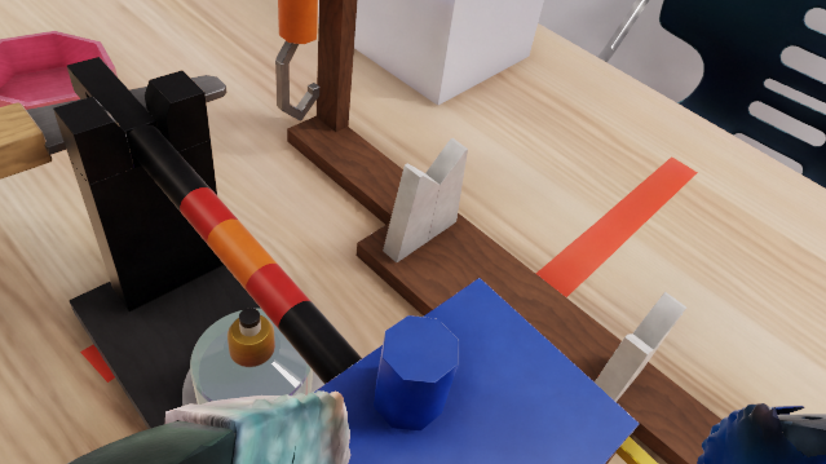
<question>need to line up on the banded rod, how much each way
Don't use digits.</question>
<answer>left by nine centimetres, up by two centimetres</answer>
<question>Sideways, where's pixel column 158, row 347 compared to the fingertips? Don't use digits.</question>
<answer>left by thirteen centimetres</answer>
<question>What's the depth to the banded rod? Don't use digits.</question>
<answer>twenty centimetres</answer>
